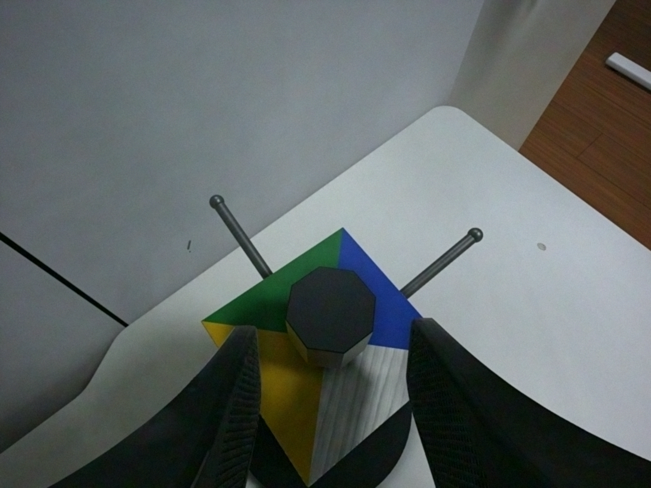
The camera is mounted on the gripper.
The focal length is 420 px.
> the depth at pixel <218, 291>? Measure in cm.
Around 35.6 cm.
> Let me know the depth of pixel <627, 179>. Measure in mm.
Around 1352 mm.
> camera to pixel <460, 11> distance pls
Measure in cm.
35.6 cm from the camera.
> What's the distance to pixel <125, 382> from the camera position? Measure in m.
I'd estimate 0.321 m.
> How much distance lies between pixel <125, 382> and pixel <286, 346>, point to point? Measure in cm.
About 23.6 cm, straight-line.
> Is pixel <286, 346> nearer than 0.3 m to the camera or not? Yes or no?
yes
